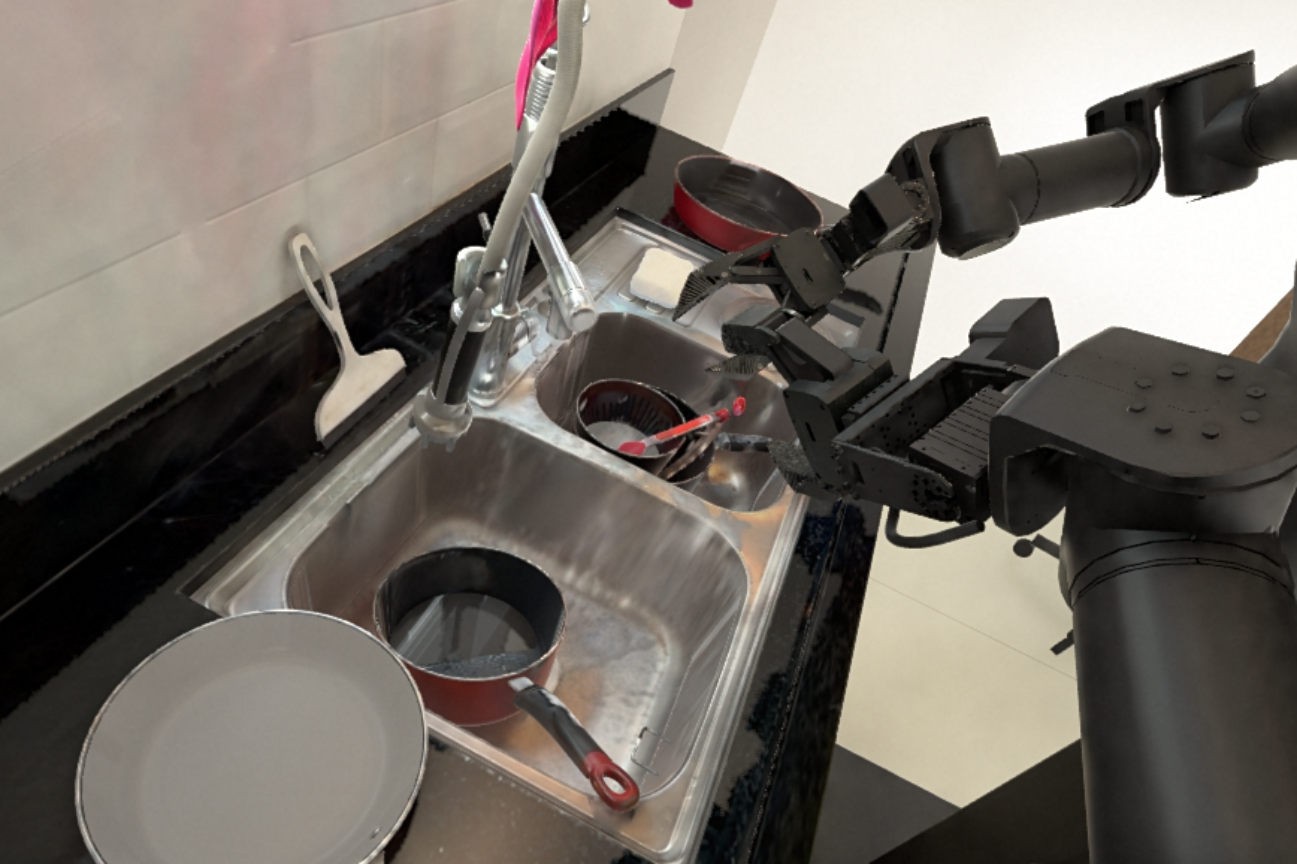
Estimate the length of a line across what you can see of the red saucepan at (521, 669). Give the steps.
Physical span ≈ 14.7 cm
Edges: (494, 721), (563, 593)
Span in pixels = √((563 − 494)² + (721 − 593)²) = 145 px
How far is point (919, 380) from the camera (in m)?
0.456
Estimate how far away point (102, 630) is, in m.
0.523
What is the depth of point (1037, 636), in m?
2.085
